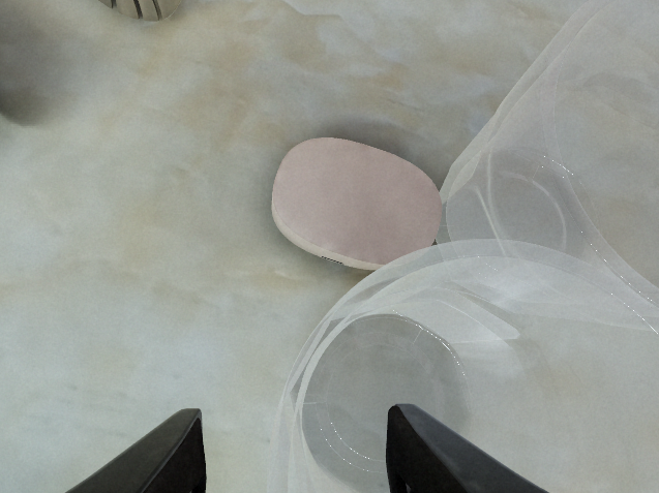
the surface at (336,147) or the surface at (56,144) nearest fingertips = surface at (336,147)
the surface at (101,330) z distance from camera (mm) = 167
the surface at (101,330) side-to-side offset from the fingertips (mm) = left 67
